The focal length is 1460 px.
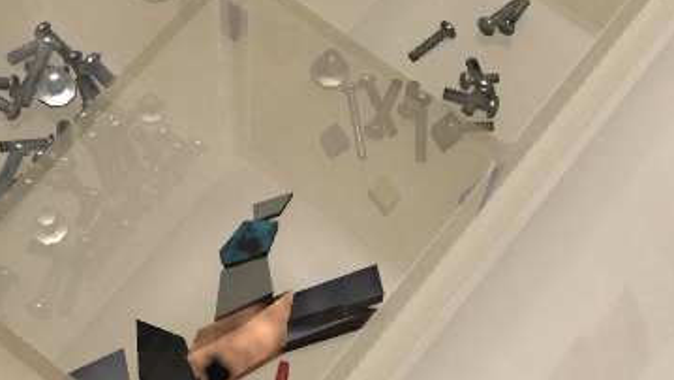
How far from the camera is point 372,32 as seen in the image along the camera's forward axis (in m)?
0.26

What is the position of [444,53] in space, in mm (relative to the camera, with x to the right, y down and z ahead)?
(19, -24, 260)

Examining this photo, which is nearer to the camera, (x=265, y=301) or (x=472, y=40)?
(x=265, y=301)

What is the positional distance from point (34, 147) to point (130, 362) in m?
0.04

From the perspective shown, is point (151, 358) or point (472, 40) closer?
point (151, 358)

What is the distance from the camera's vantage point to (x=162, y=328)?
236 millimetres

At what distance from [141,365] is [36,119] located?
49mm

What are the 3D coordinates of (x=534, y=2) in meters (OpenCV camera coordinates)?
(0.035, -0.034, 0.265)

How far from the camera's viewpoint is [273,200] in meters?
0.24

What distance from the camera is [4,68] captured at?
254 millimetres

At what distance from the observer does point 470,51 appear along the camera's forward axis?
26.0cm

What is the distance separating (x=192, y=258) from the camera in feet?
0.79

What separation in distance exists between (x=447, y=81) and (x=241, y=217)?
1.74 inches

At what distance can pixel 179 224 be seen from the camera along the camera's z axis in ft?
0.80

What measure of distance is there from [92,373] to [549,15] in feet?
0.34

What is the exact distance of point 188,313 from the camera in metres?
0.24
